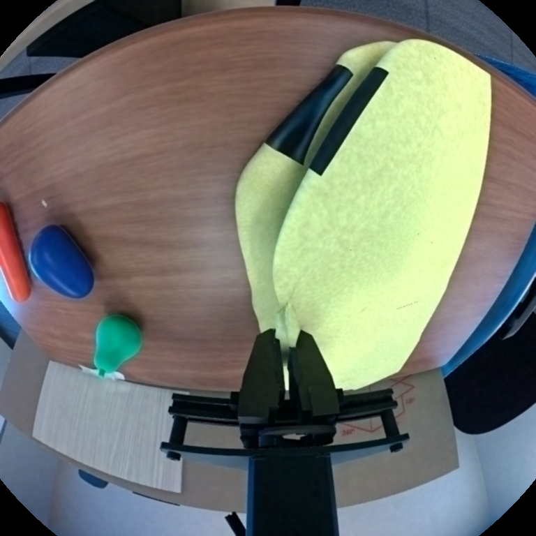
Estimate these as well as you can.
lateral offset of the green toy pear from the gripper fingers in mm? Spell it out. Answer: one hundred thirty millimetres to the left
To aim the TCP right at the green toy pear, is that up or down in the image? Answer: down
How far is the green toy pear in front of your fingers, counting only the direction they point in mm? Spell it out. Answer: eleven millimetres
